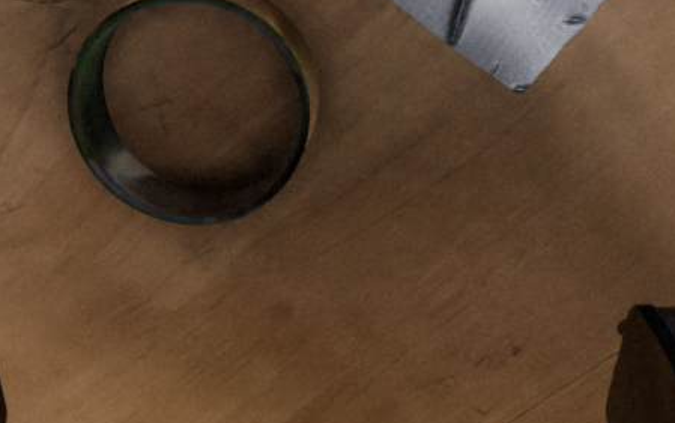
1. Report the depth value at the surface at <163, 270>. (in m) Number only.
0.309
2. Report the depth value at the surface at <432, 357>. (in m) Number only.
0.337
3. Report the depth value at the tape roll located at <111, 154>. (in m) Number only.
0.271
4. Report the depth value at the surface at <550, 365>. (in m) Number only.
0.342
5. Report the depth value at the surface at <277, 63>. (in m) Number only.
0.270
